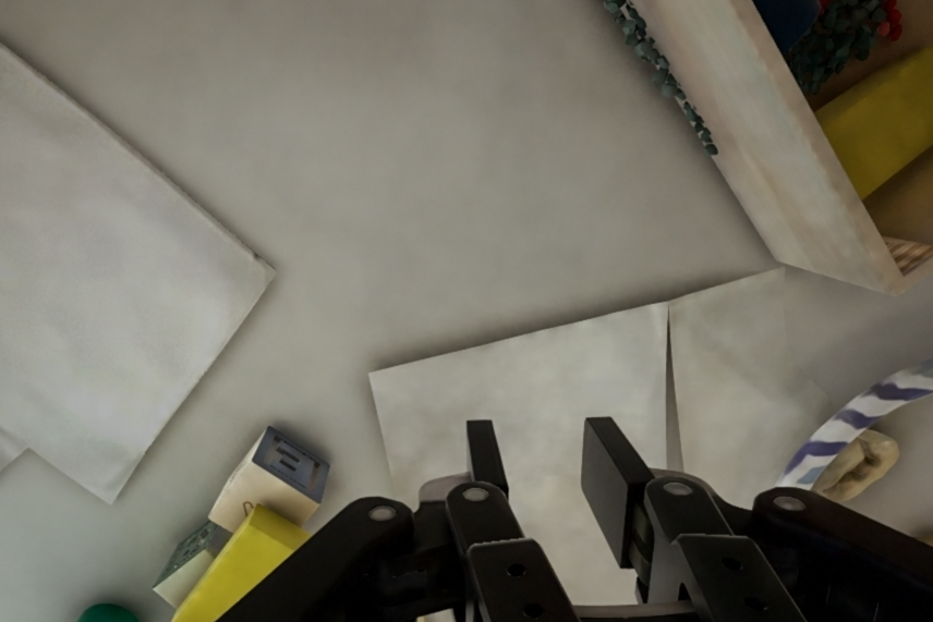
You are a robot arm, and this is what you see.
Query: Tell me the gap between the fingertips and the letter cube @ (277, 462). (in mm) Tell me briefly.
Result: The letter cube @ (277, 462) lies roughly 107 millimetres from the fingertips.
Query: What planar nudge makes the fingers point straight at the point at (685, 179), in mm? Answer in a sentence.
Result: The alignment correction needed for the point at (685, 179) in the gripper's own frame is 63 millimetres to the right and 68 millimetres up.
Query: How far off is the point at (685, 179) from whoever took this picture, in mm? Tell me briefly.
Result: The point at (685, 179) sits 224 millimetres from the camera.
